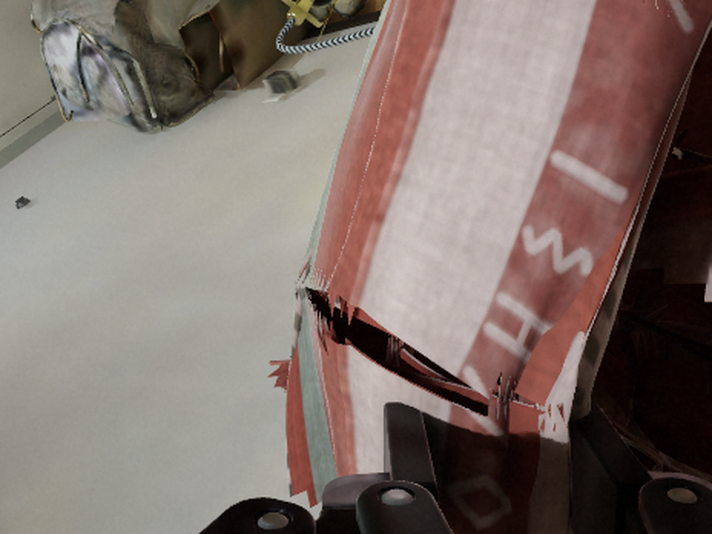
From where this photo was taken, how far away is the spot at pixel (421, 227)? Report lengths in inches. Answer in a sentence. I'd say 6.4 inches.
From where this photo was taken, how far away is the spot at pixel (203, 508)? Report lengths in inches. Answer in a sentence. I'd say 34.9 inches.
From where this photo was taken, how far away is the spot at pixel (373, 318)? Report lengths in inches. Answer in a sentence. I'd say 6.7 inches.
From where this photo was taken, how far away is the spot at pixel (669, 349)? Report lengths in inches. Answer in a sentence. I'd say 8.5 inches.
